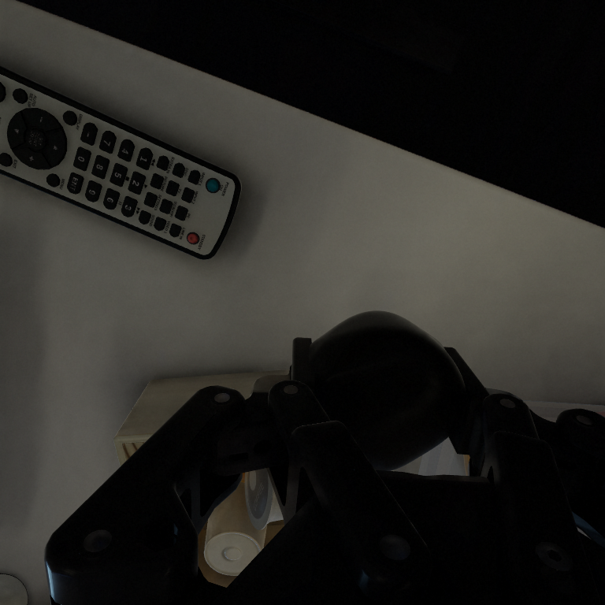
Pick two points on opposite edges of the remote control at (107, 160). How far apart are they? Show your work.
True span: about 5.1 cm
Edge pixels: (85, 209), (125, 123)
Apparent span = sqrt((125 - 85)^2 + (209 - 123)^2) = 95 px
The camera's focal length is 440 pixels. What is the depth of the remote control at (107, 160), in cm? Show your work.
Depth = focal length * true span / apparent span = 440 * 5.1 / 95 = 23.6 cm
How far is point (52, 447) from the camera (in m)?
0.310
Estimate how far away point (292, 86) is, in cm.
91.7
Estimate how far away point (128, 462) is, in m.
0.089
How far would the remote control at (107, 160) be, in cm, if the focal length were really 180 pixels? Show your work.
Depth = focal length * true span / apparent span = 180 * 5.1 / 95 = 9.7 cm
